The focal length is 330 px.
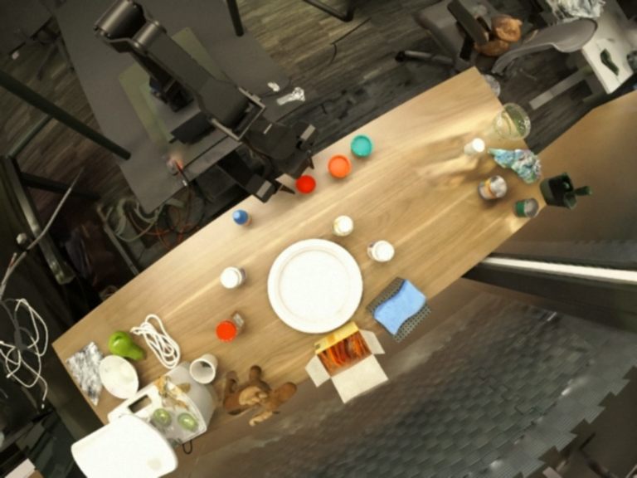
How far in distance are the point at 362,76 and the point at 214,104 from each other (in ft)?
5.36

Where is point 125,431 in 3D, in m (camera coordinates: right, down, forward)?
(-0.344, 0.343, 0.451)

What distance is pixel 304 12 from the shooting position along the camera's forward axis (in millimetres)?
1838

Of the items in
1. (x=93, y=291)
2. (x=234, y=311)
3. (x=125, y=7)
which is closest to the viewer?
(x=125, y=7)

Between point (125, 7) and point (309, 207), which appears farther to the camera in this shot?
point (309, 207)

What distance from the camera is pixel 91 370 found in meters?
0.73

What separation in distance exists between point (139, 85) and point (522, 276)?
121.2 cm

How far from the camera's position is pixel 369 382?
0.67 metres

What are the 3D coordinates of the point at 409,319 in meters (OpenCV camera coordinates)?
(0.208, 0.183, 0.722)

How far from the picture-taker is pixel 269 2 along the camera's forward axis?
1827 millimetres

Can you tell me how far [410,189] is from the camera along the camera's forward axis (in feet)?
2.57

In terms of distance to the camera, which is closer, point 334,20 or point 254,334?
point 254,334

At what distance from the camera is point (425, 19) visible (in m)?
1.35

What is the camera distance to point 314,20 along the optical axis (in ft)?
6.04

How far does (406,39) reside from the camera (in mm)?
1867

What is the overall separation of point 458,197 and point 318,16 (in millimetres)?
1761

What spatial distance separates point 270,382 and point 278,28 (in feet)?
6.64
